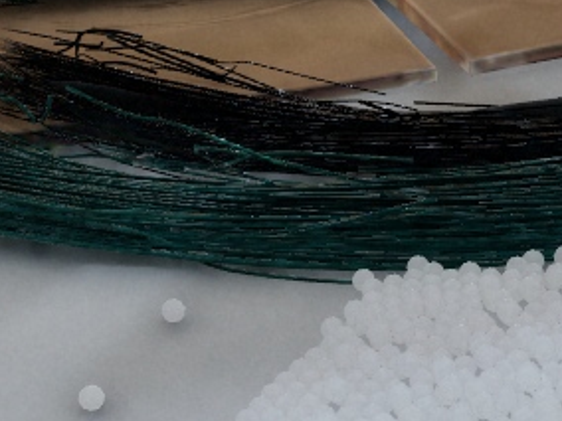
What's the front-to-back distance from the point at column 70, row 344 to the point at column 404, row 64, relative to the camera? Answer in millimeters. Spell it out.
one hundred thirty-six millimetres
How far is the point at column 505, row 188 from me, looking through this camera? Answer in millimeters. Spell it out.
four hundred eleven millimetres
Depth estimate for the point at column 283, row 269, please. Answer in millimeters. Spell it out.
four hundred two millimetres
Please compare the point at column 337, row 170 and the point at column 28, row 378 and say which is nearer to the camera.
the point at column 28, row 378
